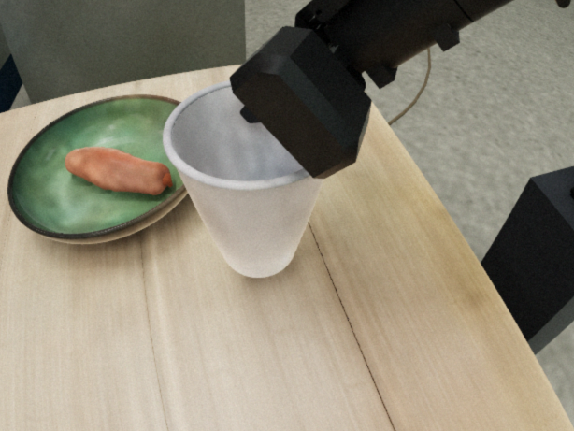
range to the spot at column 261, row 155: 307 mm.
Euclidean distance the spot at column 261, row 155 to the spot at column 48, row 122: 372 mm.
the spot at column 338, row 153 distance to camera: 171 mm.
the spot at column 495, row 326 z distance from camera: 322 mm.
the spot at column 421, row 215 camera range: 404 mm.
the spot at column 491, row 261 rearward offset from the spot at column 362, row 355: 249 mm.
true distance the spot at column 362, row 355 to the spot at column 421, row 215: 161 mm.
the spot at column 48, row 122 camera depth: 504 mm.
